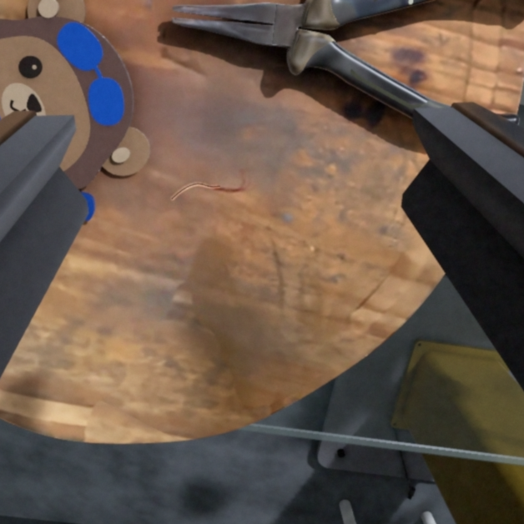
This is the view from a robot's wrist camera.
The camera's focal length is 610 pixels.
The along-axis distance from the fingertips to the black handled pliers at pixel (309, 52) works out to 14 centimetres.
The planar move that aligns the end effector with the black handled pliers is 3 centimetres to the right and 0 centimetres up.
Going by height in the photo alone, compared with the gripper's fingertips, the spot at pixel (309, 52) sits higher.
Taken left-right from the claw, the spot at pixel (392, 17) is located 7 centimetres to the right.
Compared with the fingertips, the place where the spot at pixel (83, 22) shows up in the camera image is higher.
